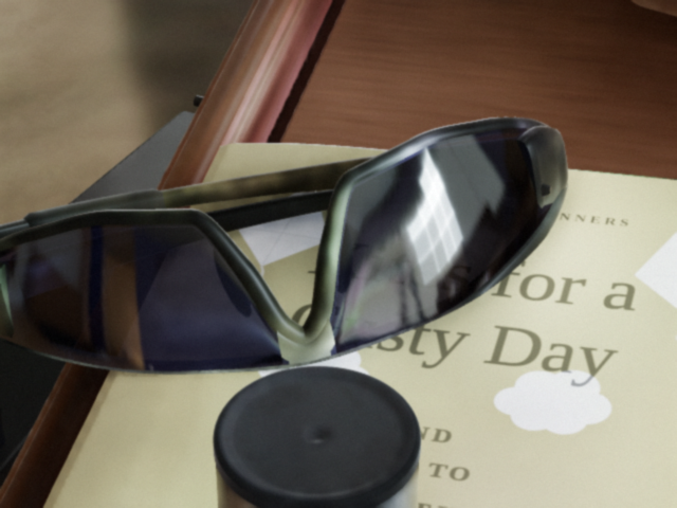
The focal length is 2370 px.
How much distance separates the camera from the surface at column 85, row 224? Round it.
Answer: The surface at column 85, row 224 sits about 0.49 metres away.
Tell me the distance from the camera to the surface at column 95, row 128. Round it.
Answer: I'd say 1.33 metres.
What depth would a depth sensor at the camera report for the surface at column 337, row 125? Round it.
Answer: About 0.62 metres.
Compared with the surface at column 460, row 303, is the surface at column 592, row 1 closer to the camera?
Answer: No.
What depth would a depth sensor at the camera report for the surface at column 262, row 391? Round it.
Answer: Estimated at 0.36 metres.
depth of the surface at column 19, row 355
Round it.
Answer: Somewhere near 0.98 metres.
